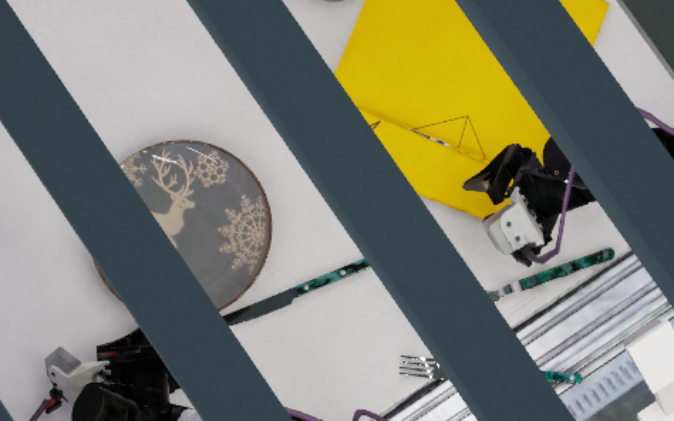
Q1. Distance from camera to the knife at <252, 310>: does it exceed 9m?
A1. No

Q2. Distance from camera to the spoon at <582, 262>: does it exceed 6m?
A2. No

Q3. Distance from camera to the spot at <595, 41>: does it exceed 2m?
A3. Yes

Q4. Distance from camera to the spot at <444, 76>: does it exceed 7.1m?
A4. No

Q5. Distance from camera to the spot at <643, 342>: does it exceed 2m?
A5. Yes

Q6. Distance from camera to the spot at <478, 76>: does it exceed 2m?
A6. Yes

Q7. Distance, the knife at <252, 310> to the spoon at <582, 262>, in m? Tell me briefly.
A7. Estimated: 0.39m.

